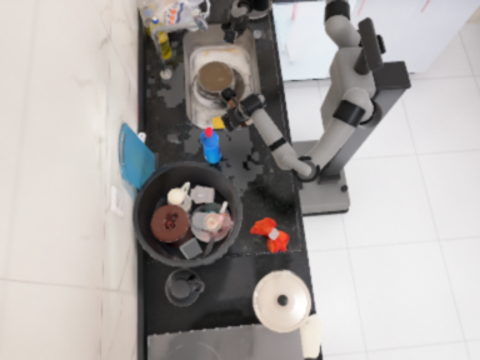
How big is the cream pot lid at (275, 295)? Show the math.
True size ≈ 18.8 cm
Edge pixels: (260, 280), (303, 323)
Size in the image = sqrt((303 - 260)^2 + (323 - 280)^2) = 61 px
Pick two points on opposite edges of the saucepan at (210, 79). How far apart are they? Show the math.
True size ≈ 17.2 cm
Edge pixels: (197, 79), (233, 79)
Size in the image = 233 - 197 = 36 px
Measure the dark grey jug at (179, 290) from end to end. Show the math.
True size ≈ 12.0 cm
Edge pixels: (170, 300), (196, 273)
Size in the image = sqrt((196 - 170)^2 + (300 - 273)^2) = 37 px
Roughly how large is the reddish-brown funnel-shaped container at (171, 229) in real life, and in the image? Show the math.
True size ≈ 13.1 cm
Edge pixels: (155, 237), (187, 215)
Size in the image = sqrt((187 - 155)^2 + (237 - 215)^2) = 39 px
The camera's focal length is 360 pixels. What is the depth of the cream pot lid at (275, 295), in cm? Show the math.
Depth = focal length * true size / size in the image = 360 * 18.8 / 61 = 111.0 cm
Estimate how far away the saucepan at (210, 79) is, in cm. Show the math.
Depth = focal length * true size / size in the image = 360 * 17.2 / 36 = 172.0 cm
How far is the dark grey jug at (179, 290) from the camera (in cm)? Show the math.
Depth = focal length * true size / size in the image = 360 * 12.0 / 37 = 116.8 cm
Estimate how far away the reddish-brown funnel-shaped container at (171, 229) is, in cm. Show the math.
Depth = focal length * true size / size in the image = 360 * 13.1 / 39 = 120.9 cm
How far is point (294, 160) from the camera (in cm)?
117.6
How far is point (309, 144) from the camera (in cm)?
233.7
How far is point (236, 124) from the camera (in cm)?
136.2
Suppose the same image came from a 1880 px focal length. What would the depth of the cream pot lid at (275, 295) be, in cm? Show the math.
Depth = focal length * true size / size in the image = 1880 * 18.8 / 61 = 579.4 cm
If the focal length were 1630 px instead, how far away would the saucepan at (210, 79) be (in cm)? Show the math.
Depth = focal length * true size / size in the image = 1630 * 17.2 / 36 = 778.8 cm
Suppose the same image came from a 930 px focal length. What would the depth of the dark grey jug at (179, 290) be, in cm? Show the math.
Depth = focal length * true size / size in the image = 930 * 12.0 / 37 = 301.6 cm
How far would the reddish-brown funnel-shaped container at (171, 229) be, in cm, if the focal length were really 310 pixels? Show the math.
Depth = focal length * true size / size in the image = 310 * 13.1 / 39 = 104.1 cm
